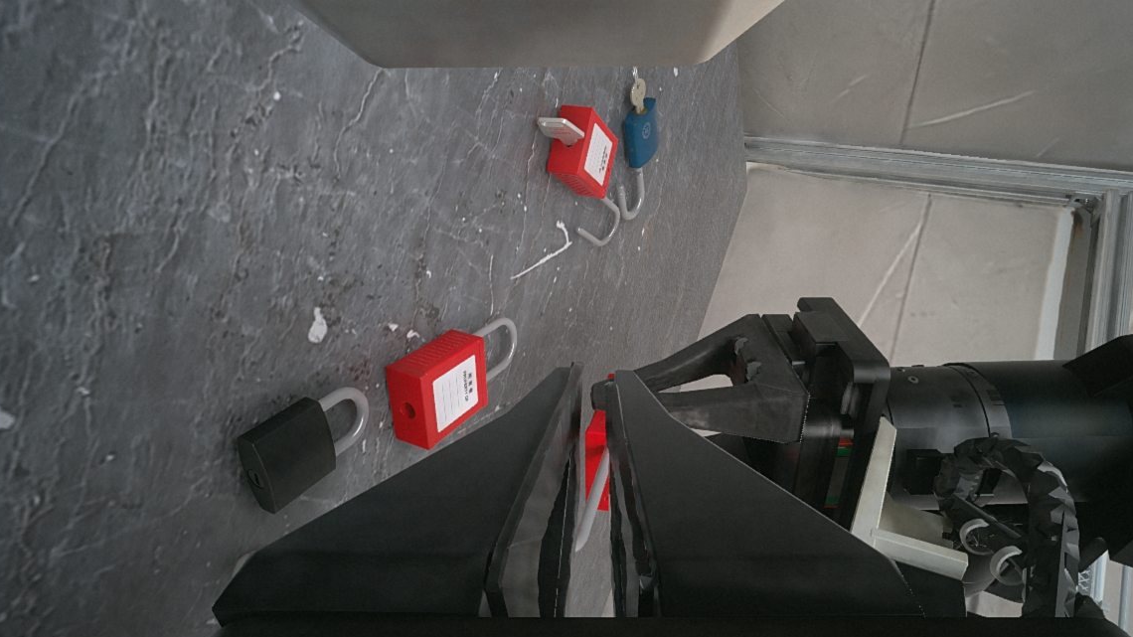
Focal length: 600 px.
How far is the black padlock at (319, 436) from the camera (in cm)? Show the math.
Physical span: about 5.0 cm
Opposite edges: (247, 480), (368, 408)
Span in pixels = sqrt((368 - 247)^2 + (480 - 408)^2) = 141 px
Depth = focal length * physical span / span in pixels = 600 * 5.0 / 141 = 21.3 cm
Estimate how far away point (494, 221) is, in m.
0.309
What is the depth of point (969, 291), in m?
0.719
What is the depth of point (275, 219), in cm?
19.8
